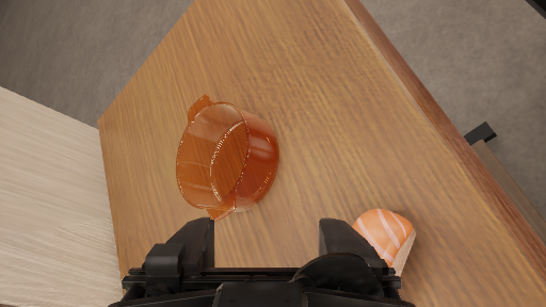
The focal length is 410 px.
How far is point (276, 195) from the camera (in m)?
0.317
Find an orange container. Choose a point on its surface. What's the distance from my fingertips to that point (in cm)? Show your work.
Where the fingertips would meet: at (266, 240), depth ≈ 19.7 cm
Orange container: at (238, 157), depth ≈ 35.1 cm
Ahead = object depth - fingertip depth = 35.1 - 19.7 = 15.4 cm
Right of the fingertips ≈ -2.6 cm
Down from the fingertips ≈ -3.8 cm
Distance = sqrt(ahead^2 + right^2 + down^2) = sqrt(15.4^2 + (-2.6)^2 + (-3.8)^2) = 16.1 cm
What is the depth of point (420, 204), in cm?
24.3
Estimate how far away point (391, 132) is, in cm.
26.5
